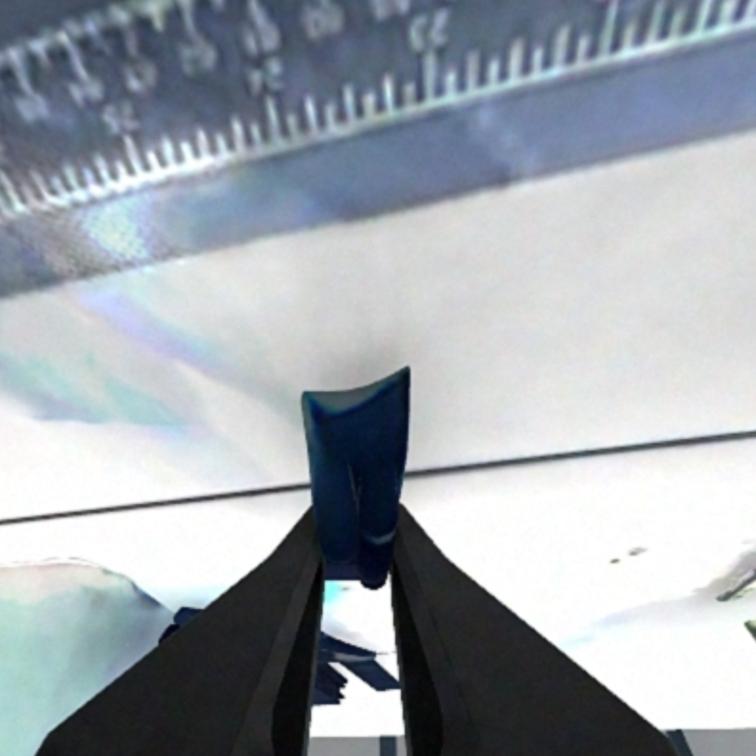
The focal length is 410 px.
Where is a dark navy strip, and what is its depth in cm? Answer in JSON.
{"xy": [363, 535], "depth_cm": 9.4}
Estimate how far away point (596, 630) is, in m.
0.232
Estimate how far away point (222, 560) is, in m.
0.179
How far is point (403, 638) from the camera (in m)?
0.092
